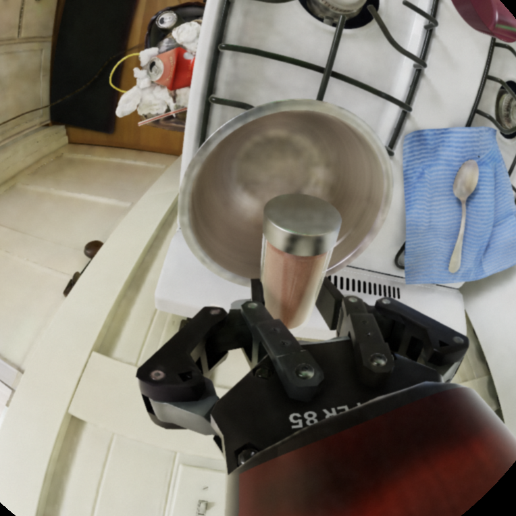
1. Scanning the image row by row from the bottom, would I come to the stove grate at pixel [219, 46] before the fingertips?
no
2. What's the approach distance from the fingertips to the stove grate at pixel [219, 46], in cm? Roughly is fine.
7
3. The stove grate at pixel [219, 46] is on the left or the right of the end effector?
left
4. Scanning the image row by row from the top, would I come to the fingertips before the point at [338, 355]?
yes
